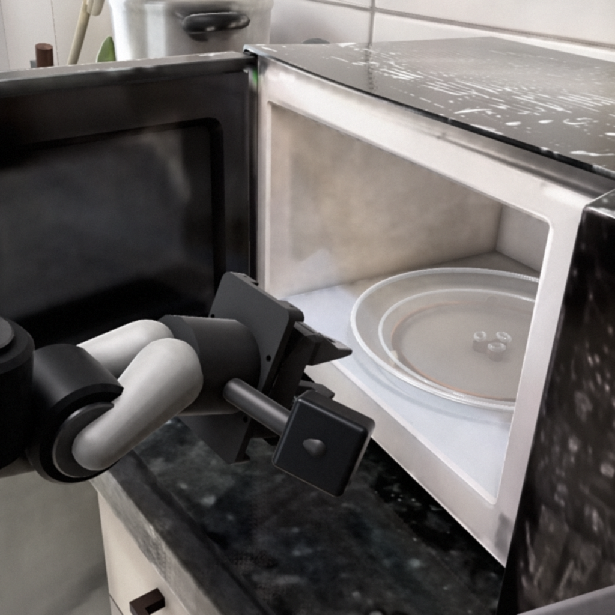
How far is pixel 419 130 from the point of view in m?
0.442

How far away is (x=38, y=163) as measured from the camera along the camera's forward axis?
52.1cm

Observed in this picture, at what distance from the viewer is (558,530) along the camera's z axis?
356mm

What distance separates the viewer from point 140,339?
39.8 centimetres

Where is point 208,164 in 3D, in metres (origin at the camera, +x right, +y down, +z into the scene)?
(-0.083, -0.120, 0.615)

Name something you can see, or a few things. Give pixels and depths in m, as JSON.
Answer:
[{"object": "beige rod", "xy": [80, 32], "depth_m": 1.551}]

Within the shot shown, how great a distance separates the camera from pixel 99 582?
2.606 ft

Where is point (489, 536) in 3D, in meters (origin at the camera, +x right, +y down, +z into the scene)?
(0.115, 0.144, 0.465)

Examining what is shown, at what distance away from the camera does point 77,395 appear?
13.80 inches

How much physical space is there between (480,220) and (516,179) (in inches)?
16.08

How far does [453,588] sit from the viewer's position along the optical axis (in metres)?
0.469

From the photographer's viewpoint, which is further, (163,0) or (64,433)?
(163,0)

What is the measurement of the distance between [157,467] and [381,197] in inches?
12.80

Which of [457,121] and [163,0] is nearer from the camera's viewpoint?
[457,121]

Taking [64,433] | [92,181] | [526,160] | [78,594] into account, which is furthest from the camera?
[78,594]

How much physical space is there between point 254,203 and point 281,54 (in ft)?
0.442

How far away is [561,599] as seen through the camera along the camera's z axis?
1.197 ft

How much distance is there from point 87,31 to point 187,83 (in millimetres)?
1316
